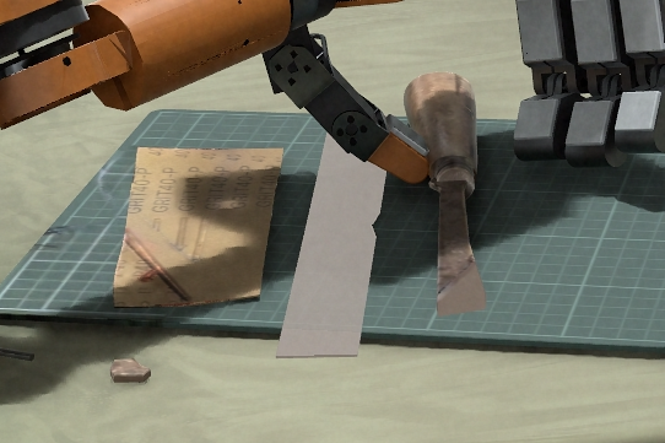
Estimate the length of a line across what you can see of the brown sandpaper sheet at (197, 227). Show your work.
Actual size ≈ 7.3 cm
Edge pixels: (125, 227), (269, 228)
Size in pixels = √((269 − 125)² + (228 − 227)²) = 144 px
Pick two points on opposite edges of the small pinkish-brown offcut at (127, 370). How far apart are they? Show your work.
Actual size ≈ 1.8 cm
Edge pixels: (110, 370), (150, 370)
Size in pixels = 150 − 110 = 40 px
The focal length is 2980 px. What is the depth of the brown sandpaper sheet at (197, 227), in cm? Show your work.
Distance from the camera = focal length × actual size / size in pixels = 2980 × 7.3 / 144 = 151.1 cm
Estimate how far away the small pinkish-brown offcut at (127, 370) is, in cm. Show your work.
Distance from the camera = focal length × actual size / size in pixels = 2980 × 1.8 / 40 = 134.1 cm
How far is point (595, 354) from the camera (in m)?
1.328
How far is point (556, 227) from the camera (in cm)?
145.9
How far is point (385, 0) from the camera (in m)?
1.355
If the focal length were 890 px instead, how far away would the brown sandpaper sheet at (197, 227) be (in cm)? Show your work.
Distance from the camera = focal length × actual size / size in pixels = 890 × 7.3 / 144 = 45.1 cm
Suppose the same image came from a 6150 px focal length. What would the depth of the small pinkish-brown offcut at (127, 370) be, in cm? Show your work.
Distance from the camera = focal length × actual size / size in pixels = 6150 × 1.8 / 40 = 276.8 cm
